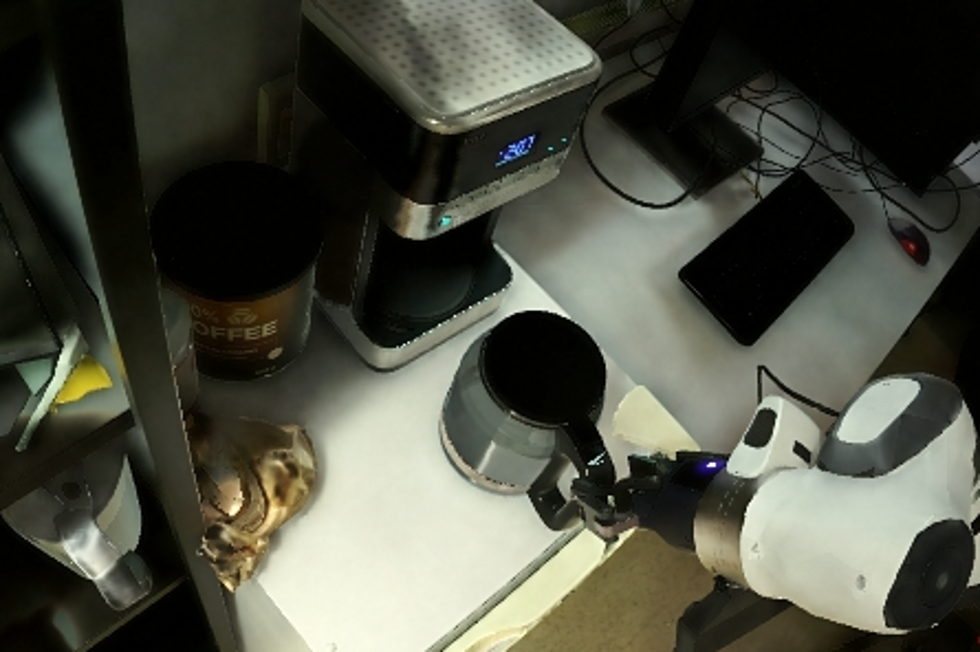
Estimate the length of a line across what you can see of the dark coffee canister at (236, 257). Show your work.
Actual size ≈ 22.9 cm
Edges: (236, 160), (236, 383)
Size in pixels = 383 - 160 = 223 px
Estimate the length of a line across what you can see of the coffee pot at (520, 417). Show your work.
Actual size ≈ 18.7 cm
Edges: (496, 495), (587, 332)
Size in pixels = √((587 - 496)² + (495 - 332)²) = 187 px
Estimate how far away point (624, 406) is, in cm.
90.2
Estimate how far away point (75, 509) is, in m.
0.612
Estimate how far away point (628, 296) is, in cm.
117.8
